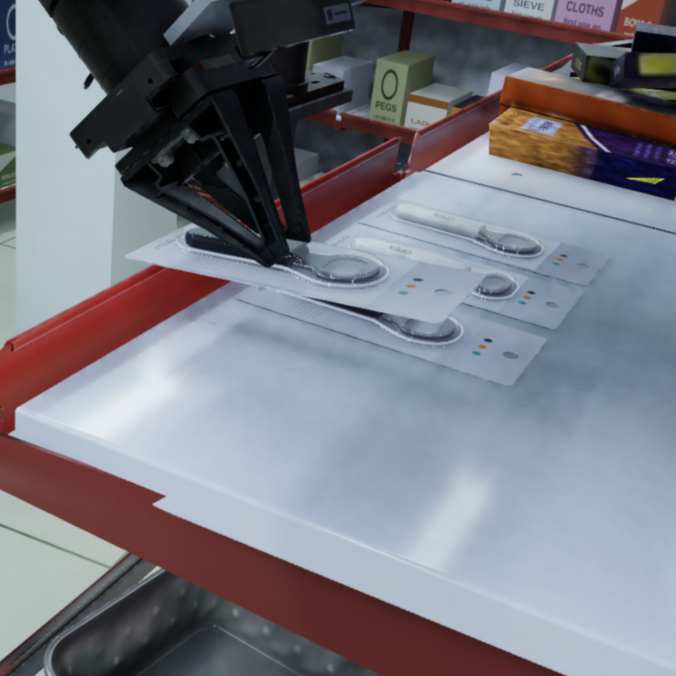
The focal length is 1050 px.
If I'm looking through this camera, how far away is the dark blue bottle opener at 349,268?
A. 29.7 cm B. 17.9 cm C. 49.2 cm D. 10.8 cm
C. 49.2 cm
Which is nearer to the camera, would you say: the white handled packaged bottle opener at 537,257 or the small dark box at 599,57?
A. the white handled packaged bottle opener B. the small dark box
A. the white handled packaged bottle opener
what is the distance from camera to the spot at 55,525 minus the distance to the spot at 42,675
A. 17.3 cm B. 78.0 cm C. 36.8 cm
C. 36.8 cm
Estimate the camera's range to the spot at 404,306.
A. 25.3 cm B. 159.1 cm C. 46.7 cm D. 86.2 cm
C. 46.7 cm
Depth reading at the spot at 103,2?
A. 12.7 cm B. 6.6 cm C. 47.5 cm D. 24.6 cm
C. 47.5 cm
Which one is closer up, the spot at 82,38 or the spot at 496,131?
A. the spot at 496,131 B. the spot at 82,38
B. the spot at 82,38
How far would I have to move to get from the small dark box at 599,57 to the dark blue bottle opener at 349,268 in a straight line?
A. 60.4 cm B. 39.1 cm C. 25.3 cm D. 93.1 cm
A. 60.4 cm
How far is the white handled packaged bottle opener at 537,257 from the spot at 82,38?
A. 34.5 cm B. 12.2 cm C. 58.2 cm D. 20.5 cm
A. 34.5 cm
